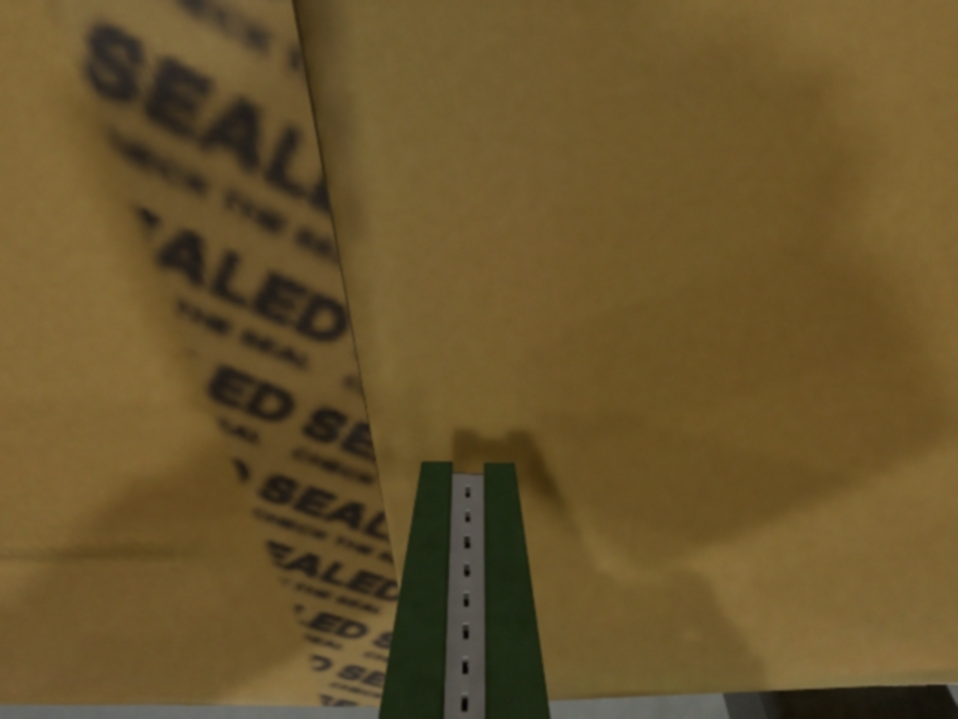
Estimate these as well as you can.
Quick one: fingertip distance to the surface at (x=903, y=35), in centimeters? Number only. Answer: 8.7
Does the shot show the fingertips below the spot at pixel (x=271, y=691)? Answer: no
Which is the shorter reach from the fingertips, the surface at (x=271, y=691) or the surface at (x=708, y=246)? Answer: surface at (x=708, y=246)
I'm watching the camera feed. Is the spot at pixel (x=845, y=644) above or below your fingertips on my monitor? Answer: below
